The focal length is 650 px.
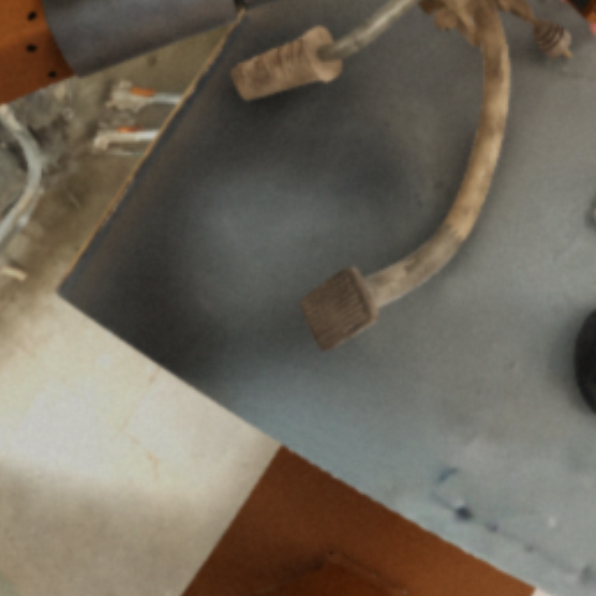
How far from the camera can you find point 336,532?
116.4 centimetres

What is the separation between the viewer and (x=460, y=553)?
3.582ft

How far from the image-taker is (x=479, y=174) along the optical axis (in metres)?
0.458

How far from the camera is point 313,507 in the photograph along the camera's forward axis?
1.191m

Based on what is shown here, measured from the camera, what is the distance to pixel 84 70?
0.934ft

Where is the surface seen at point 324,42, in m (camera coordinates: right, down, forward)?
(0.025, -0.200, 0.483)

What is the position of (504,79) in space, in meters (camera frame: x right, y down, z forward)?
(0.160, -0.159, 0.454)

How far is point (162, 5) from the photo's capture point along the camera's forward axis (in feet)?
0.874

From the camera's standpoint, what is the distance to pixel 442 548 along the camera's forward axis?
3.621ft

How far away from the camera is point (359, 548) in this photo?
1143 millimetres

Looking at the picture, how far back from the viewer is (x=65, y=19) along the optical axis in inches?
10.26
